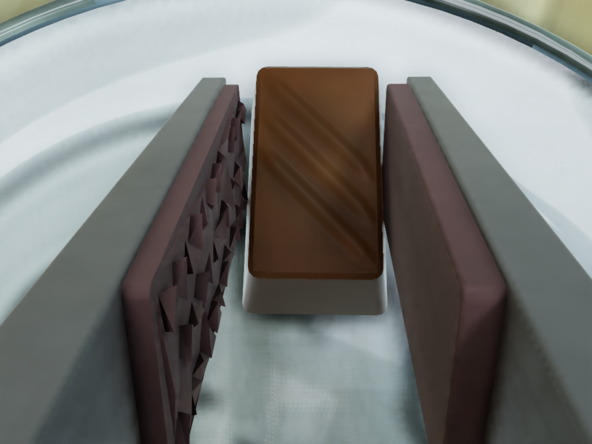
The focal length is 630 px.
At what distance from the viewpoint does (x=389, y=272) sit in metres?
0.108

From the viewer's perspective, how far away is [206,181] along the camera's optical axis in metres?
0.064

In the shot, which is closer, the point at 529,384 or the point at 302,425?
the point at 529,384

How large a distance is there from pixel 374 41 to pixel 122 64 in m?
0.047

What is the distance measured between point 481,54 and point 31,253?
0.287ft

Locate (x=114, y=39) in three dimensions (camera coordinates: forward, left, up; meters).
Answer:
(0.117, 0.034, 0.034)

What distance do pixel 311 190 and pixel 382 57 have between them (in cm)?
4.2

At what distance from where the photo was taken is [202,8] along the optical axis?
117 mm

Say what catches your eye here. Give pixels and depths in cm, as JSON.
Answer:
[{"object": "brown chocolate bar", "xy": [309, 140], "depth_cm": 9.0}]

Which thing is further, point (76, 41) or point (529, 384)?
point (76, 41)

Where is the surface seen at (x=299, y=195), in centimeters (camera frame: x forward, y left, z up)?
(8.7, -0.1, 0.4)

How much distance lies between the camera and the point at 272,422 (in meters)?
0.101

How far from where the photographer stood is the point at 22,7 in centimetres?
13.4

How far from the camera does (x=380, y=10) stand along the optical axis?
11.6 cm

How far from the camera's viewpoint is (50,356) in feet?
0.116

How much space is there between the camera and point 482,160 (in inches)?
2.41

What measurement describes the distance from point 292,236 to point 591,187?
0.057 meters
